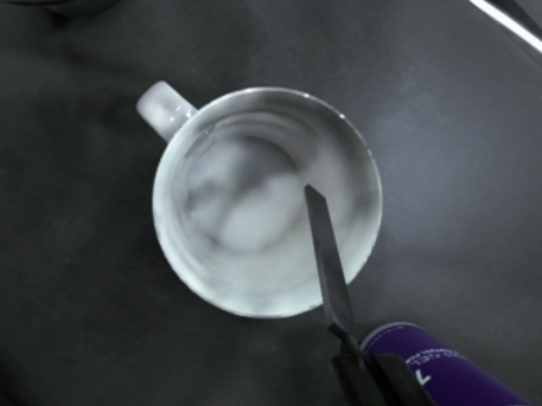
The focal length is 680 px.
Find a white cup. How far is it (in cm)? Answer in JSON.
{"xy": [205, 216], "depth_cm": 35.3}
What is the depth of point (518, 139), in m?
0.368
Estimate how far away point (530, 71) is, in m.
0.366
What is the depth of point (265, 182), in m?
0.354
